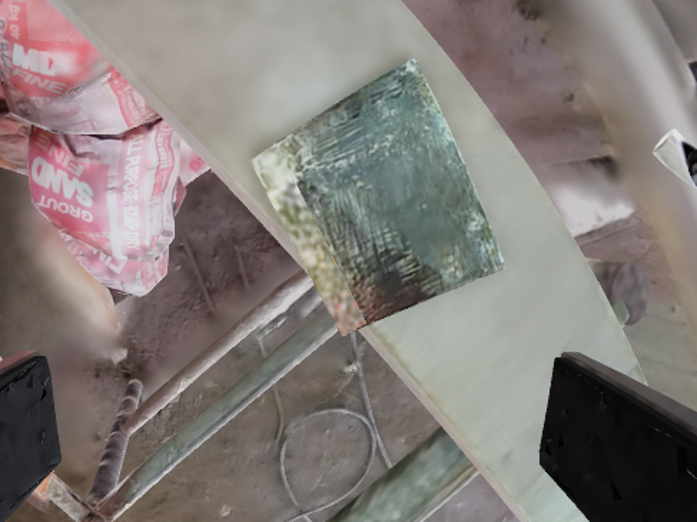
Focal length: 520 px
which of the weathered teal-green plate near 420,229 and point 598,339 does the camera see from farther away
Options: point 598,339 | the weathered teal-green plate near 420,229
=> point 598,339
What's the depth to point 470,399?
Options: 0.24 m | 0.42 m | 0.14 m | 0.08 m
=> 0.24 m
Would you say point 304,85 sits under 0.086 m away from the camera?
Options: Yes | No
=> No
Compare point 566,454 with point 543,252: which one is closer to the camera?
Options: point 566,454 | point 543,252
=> point 566,454
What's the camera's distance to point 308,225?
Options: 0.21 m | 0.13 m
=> 0.21 m
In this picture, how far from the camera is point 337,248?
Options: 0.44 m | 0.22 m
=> 0.22 m
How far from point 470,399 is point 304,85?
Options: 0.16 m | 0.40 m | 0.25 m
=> 0.16 m
